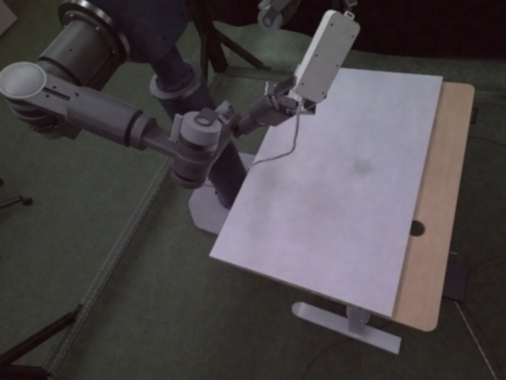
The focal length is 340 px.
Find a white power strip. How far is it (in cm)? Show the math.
Location: (324, 65)
Edge pixels: (307, 50), (340, 66)
Span in the image = sqrt((340 - 307)^2 + (66 - 50)^2) = 37 px
Real span ≈ 7.4 cm
Distance = focal length * real span / span in the image = 340 * 7.4 / 37 = 68.0 cm
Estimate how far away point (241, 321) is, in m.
1.482
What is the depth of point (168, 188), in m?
1.956
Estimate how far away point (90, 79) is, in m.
0.818
